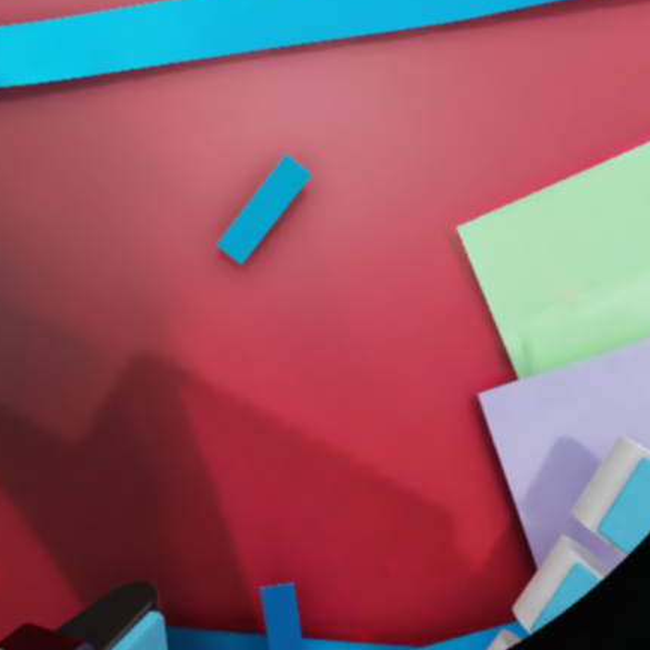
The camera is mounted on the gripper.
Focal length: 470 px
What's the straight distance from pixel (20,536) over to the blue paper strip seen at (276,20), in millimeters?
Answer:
184 mm.
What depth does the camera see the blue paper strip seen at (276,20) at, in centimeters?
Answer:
13.8 cm.
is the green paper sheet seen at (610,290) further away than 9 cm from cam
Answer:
Yes.
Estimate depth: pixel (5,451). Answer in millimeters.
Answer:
149 mm.
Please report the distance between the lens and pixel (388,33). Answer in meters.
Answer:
0.146 m.
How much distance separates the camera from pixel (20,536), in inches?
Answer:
6.0 in.
